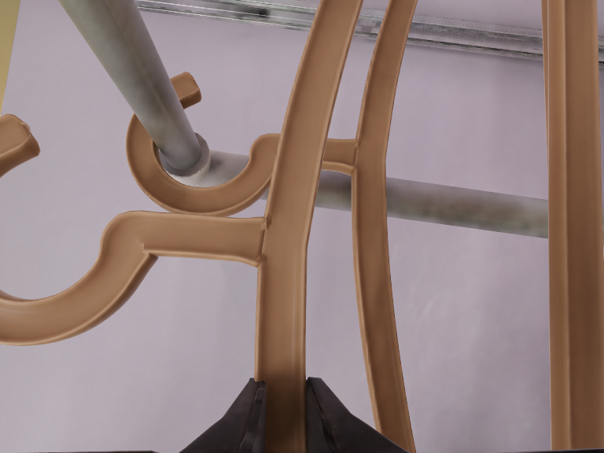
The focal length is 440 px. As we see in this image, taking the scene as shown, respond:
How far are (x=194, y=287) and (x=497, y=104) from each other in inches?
20.60

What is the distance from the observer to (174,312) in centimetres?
62.4

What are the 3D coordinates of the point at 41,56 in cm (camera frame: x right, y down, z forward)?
(-38.9, -25.4, 64.9)

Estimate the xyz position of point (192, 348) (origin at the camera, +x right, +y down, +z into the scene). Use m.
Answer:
(-0.157, 0.173, 0.621)

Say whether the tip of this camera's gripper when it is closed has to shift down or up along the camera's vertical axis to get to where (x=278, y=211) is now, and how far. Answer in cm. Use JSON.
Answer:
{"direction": "up", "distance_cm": 5.0}

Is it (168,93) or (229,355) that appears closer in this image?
(168,93)

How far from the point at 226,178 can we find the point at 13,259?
542 millimetres

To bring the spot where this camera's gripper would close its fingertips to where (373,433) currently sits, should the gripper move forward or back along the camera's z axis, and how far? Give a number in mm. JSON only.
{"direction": "back", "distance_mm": 48}

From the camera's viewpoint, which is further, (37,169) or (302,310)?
(37,169)

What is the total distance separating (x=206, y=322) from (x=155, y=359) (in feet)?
0.288

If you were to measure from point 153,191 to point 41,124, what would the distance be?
0.556 metres

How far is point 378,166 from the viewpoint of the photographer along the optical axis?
211 mm

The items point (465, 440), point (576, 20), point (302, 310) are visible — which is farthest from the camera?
point (465, 440)

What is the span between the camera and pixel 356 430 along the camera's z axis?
9.0 centimetres

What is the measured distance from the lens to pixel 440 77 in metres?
0.654

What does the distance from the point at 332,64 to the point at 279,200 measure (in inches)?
2.08

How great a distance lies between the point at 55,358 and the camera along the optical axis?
618mm

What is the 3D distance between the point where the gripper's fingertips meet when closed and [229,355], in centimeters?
51.5

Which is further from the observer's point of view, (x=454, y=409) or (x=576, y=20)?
(x=454, y=409)

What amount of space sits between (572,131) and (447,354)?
0.531 m

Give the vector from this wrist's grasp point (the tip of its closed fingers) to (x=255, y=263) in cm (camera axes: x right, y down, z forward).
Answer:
(-1.0, -3.3, 0.3)

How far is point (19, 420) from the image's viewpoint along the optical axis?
61.1 cm

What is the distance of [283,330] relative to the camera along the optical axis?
138 millimetres

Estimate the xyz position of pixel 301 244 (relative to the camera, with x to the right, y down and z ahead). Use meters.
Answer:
(0.000, 0.006, 0.141)

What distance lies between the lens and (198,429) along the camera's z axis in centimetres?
61.3

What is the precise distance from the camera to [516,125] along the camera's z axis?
25.58 inches

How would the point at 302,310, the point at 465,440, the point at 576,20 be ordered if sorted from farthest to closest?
the point at 465,440 > the point at 576,20 > the point at 302,310
